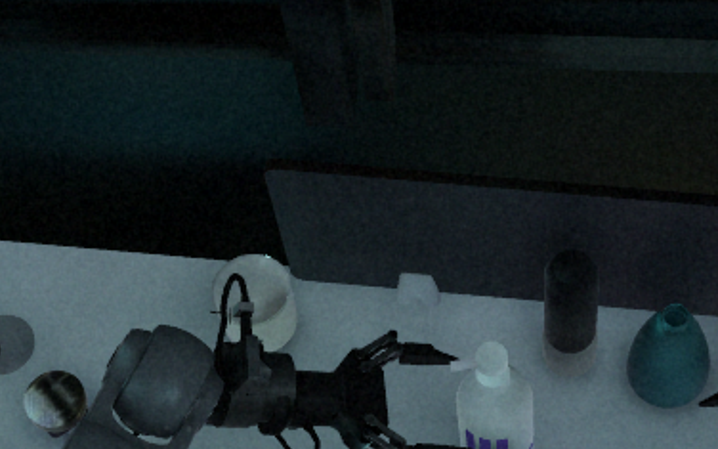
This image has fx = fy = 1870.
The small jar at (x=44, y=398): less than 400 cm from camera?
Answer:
Yes
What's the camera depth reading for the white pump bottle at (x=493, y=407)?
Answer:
It's 167 cm away.
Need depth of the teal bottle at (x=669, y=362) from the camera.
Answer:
It's roughly 178 cm from the lens.
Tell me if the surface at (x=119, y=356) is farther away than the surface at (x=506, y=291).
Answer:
No
